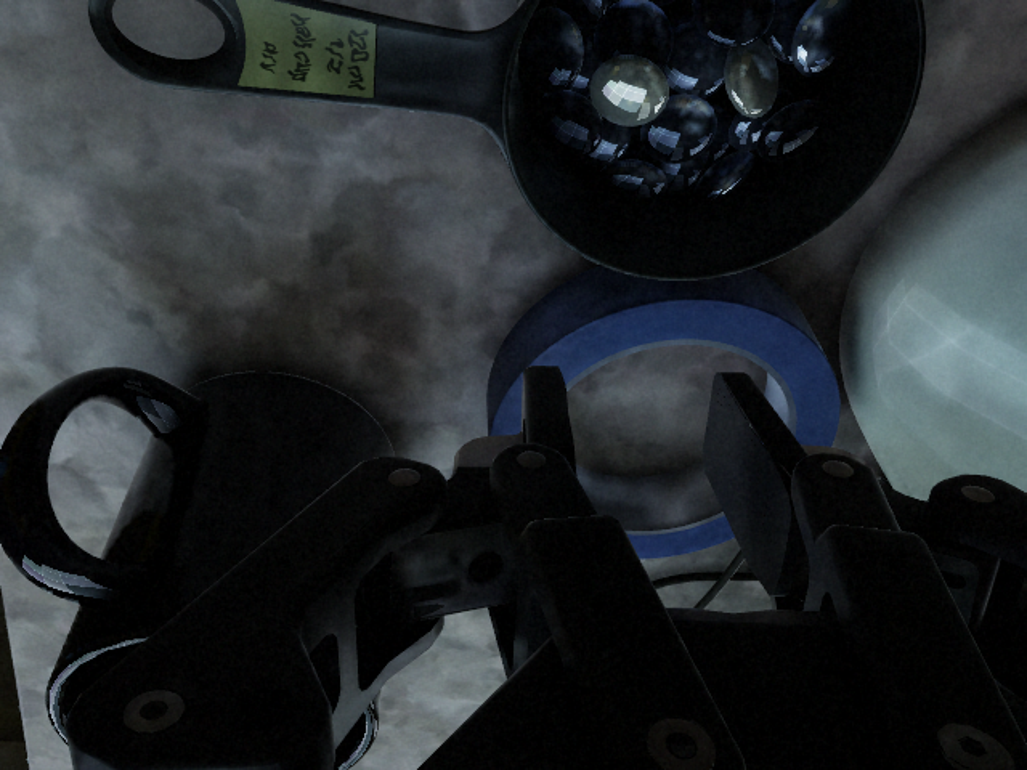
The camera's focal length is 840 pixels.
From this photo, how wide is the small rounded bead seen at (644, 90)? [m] 0.017
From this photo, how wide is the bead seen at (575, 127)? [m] 0.017
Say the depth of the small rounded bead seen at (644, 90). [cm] 18.4
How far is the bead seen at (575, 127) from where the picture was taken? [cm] 19.3
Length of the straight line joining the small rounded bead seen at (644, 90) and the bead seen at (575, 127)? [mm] 18
